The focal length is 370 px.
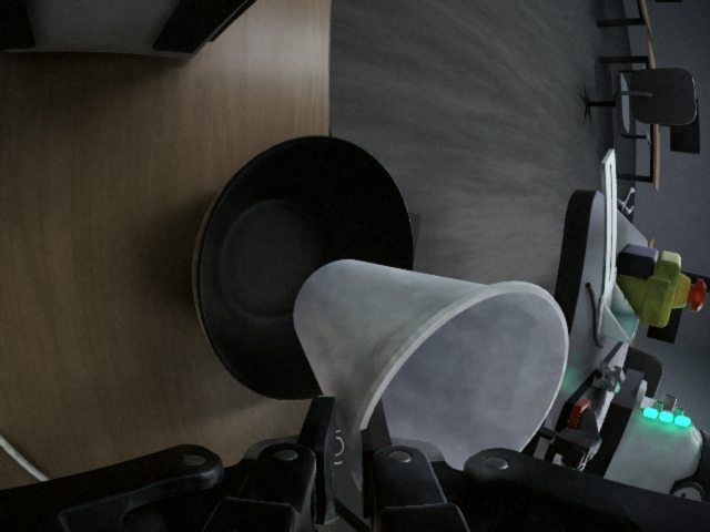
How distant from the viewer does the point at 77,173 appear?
6.90 inches

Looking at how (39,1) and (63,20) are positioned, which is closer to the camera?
(39,1)

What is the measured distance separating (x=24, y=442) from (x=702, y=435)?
651 millimetres

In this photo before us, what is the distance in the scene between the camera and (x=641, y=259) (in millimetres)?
292

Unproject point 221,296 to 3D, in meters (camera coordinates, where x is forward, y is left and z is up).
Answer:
(0.250, 0.095, -0.022)

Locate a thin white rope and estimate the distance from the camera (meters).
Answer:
(46, 478), 0.169 meters

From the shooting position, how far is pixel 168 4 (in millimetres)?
126

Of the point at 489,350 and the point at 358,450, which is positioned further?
the point at 489,350

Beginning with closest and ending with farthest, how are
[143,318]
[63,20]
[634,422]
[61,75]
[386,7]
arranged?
[63,20] < [61,75] < [143,318] < [634,422] < [386,7]

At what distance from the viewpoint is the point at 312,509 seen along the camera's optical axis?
69mm

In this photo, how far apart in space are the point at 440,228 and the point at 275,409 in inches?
47.35

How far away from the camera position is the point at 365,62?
102.3cm

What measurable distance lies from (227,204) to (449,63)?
1.384m

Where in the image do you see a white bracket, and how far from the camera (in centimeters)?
(610, 324), 28.3 centimeters

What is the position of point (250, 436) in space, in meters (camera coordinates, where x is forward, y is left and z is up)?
(0.292, 0.093, -0.151)

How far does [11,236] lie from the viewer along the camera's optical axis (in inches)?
6.00

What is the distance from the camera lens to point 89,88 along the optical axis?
0.548ft

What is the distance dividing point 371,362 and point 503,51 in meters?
1.972

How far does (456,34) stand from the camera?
50.58 inches
